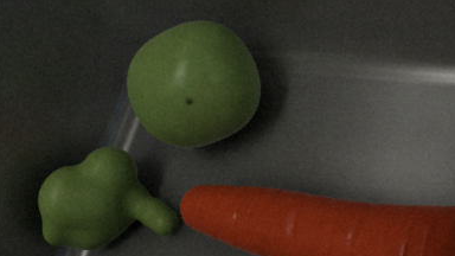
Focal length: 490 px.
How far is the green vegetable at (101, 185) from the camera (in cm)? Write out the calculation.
Real size: about 2.7 cm
Edge pixels: (95, 150), (112, 239)
Size in pixels = sqrt((112 - 95)^2 + (239 - 150)^2) = 91 px
Depth = focal length * real size / size in pixels = 490 * 2.7 / 91 = 14.5 cm
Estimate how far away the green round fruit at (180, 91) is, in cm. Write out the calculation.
Real size: about 3.5 cm
Edge pixels: (135, 114), (252, 56)
Size in pixels = sqrt((252 - 135)^2 + (114 - 56)^2) = 131 px
Depth = focal length * real size / size in pixels = 490 * 3.5 / 131 = 13.1 cm
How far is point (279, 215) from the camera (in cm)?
10.7
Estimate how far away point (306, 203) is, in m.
0.107
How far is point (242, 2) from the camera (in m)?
0.137
